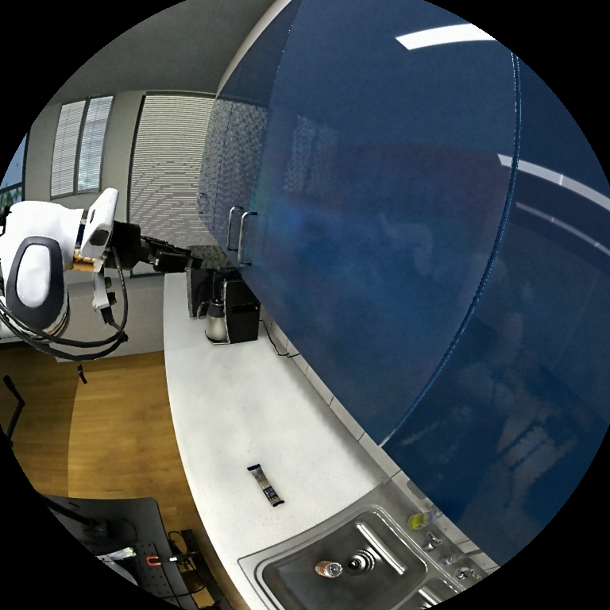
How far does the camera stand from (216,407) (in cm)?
77.7

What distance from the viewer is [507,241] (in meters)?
0.090

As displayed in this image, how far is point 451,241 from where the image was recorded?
0.398 feet

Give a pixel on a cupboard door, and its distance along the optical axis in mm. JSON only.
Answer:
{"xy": [207, 202], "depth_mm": 923}

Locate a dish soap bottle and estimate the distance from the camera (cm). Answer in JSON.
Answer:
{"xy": [423, 519], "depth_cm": 38.9}

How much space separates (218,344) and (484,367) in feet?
3.790

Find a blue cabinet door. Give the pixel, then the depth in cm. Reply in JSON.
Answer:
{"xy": [255, 98], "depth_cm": 38.3}

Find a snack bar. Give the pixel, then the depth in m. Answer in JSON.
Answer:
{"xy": [264, 484], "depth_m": 0.536}

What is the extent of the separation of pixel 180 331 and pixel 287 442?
83.2 centimetres

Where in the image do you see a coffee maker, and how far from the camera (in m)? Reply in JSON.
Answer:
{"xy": [247, 314], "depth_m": 1.095}

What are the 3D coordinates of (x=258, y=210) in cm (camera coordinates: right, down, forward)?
(-8.6, -17.5, 38.4)

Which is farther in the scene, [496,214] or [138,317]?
[138,317]

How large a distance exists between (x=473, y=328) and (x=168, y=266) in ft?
1.180

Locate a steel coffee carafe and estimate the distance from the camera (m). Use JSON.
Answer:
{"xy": [212, 324], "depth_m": 1.084}

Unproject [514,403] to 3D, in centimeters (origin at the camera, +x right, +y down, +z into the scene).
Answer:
(13.0, 6.1, 8.7)

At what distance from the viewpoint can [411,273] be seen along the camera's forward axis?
0.152 m

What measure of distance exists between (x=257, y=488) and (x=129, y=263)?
700 millimetres

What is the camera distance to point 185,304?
1377mm

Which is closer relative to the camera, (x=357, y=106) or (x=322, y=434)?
(x=357, y=106)

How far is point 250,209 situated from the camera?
1.379ft

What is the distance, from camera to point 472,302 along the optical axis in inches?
4.54

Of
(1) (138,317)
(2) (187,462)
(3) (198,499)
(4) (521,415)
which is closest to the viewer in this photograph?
(4) (521,415)

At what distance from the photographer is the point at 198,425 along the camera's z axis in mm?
685
